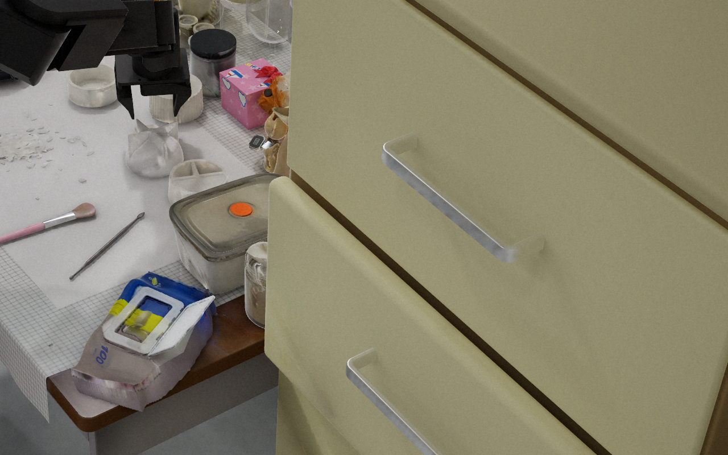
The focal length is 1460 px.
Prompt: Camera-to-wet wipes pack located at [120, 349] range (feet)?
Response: about 5.9 ft

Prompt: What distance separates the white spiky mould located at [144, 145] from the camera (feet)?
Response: about 6.9 ft

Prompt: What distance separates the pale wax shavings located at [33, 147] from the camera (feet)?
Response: about 7.0 ft

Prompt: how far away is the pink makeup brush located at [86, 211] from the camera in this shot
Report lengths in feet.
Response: about 6.6 ft

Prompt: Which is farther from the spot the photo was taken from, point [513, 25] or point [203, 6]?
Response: point [203, 6]

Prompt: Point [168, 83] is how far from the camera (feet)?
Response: about 6.8 ft

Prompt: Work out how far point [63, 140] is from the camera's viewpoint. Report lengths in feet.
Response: about 7.1 ft

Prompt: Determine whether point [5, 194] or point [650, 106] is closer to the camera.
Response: point [650, 106]

